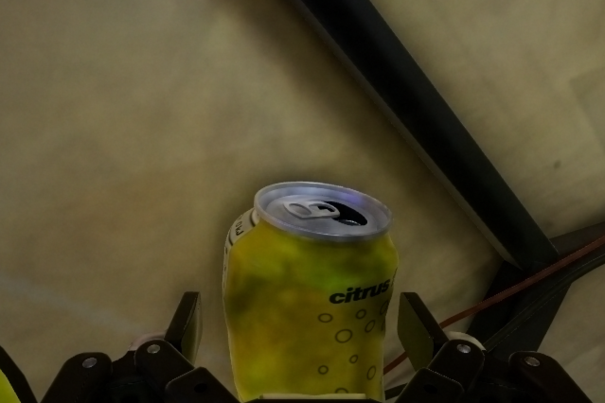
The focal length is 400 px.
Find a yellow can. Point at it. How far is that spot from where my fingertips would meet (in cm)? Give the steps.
Where the fingertips would meet: pixel (298, 294), depth ≈ 18.6 cm
Yellow can: pixel (332, 325), depth ≈ 14.7 cm
Forward = object depth - fingertip depth = 14.7 - 18.6 = -3.9 cm
Right of the fingertips ≈ 1.0 cm
Down from the fingertips ≈ 0.2 cm
Straight-line distance = sqrt(forward^2 + right^2 + down^2) = sqrt((-3.9)^2 + 1.0^2 + 0.2^2) = 4.0 cm
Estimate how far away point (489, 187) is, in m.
0.208
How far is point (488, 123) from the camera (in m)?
0.213
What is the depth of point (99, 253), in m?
0.166
